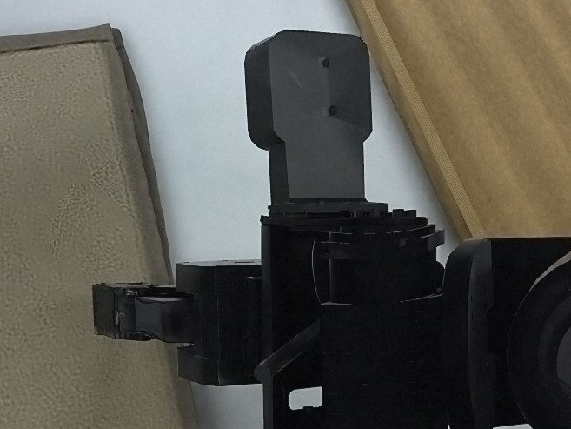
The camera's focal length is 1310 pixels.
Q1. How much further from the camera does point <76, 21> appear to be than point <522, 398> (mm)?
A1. roughly 412mm

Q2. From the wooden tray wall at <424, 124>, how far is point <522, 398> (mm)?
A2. roughly 385mm

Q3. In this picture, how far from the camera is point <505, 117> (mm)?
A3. roughly 849mm

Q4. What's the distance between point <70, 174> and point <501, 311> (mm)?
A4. roughly 330mm

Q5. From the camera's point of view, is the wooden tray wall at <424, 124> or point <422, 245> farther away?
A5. the wooden tray wall at <424, 124>

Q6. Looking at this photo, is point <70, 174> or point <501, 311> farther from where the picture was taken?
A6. point <70, 174>

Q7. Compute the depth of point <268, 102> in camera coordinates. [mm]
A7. roughly 550mm

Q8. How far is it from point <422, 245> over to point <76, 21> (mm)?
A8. roughly 441mm

